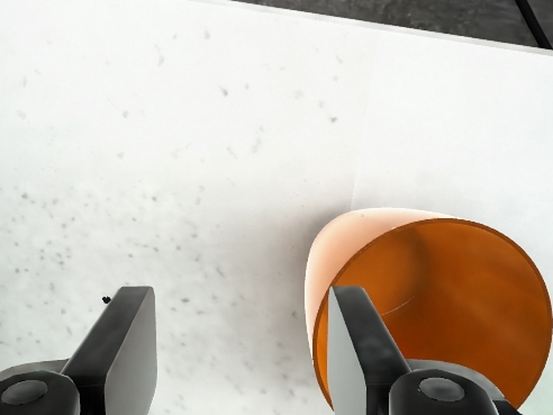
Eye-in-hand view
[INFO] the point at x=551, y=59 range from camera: 24.5 centimetres.
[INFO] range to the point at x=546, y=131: 25.2 centimetres.
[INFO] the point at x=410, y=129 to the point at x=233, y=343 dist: 12.5 centimetres.
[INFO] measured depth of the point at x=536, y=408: 28.2 centimetres.
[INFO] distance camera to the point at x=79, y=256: 23.4 centimetres.
